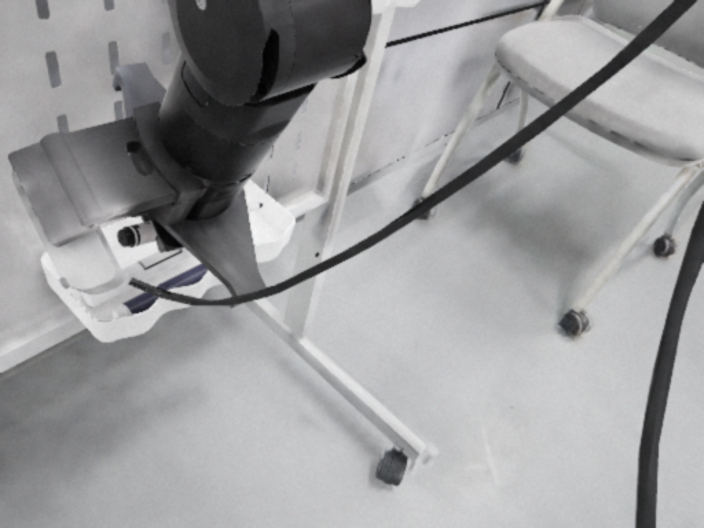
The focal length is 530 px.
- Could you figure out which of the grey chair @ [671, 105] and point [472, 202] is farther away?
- Point [472, 202]
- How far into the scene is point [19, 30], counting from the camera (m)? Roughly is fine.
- 0.30 meters
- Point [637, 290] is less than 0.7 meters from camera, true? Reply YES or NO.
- NO
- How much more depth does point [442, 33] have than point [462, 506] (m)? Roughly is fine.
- 0.40 meters
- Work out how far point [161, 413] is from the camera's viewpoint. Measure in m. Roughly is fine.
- 0.81 meters
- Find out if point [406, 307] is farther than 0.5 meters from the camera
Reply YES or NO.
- YES
